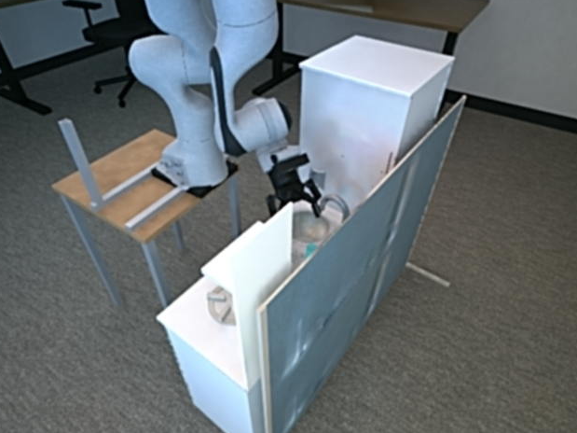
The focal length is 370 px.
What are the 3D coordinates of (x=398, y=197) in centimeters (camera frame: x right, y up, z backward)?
(29.7, 5.1, -100.3)

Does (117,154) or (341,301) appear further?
(117,154)

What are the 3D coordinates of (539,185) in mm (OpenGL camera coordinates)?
(1448, 180, -2154)

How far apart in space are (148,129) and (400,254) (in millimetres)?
1958

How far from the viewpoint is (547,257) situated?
1740 millimetres

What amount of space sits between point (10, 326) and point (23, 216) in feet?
2.277

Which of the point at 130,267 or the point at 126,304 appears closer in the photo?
the point at 126,304

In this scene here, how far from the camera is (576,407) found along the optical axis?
124.1cm

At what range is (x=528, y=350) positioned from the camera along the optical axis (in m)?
1.390

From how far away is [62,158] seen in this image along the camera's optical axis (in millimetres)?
2293

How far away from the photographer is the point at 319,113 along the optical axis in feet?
3.395

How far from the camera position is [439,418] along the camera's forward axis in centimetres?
120.7

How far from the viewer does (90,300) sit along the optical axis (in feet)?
4.988

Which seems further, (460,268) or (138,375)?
(460,268)

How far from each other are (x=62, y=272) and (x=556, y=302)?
6.935 feet

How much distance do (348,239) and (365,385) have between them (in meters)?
0.742

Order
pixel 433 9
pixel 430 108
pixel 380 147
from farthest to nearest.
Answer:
pixel 433 9
pixel 430 108
pixel 380 147

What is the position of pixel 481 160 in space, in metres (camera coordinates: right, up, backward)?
(1.208, 0.347, -2.334)

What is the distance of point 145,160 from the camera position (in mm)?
1187

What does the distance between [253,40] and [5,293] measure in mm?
1563

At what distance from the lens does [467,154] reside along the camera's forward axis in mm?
2387

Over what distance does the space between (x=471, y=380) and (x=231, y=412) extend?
33.98 inches

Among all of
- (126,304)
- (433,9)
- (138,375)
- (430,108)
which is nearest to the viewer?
(430,108)
